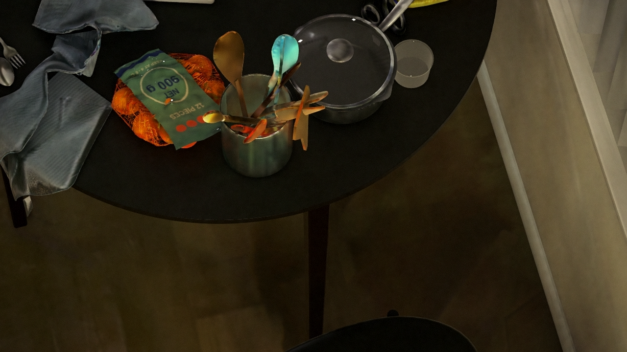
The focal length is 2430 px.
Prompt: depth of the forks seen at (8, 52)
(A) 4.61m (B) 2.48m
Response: A

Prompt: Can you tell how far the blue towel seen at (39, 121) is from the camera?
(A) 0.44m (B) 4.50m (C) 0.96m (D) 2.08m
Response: B

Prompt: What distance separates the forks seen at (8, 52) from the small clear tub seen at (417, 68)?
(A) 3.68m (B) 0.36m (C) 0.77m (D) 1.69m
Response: C

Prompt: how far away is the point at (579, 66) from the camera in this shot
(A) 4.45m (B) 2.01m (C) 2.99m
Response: A

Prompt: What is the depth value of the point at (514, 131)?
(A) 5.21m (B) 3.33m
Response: A

